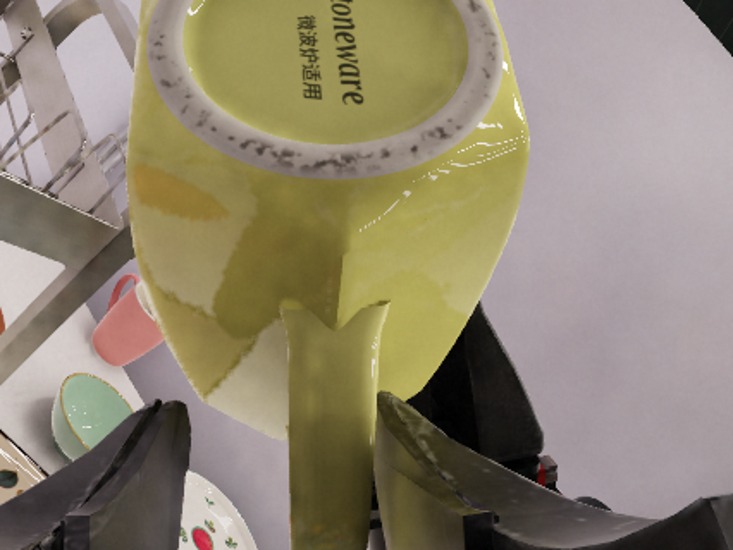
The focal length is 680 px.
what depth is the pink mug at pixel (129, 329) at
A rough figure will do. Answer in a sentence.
In this image, the depth of the pink mug at pixel (129, 329) is roughly 85 centimeters.

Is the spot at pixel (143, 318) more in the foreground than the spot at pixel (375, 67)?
no

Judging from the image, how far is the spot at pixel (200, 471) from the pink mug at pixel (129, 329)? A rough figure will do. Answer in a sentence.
Taking depth into account, the spot at pixel (200, 471) and the pink mug at pixel (129, 329) are 25 centimeters apart.

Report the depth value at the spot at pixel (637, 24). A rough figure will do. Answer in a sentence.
The spot at pixel (637, 24) lies at roughly 84 centimeters from the camera.

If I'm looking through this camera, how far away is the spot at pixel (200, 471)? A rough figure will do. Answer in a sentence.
Relative to the camera, the spot at pixel (200, 471) sits at a depth of 95 centimeters.

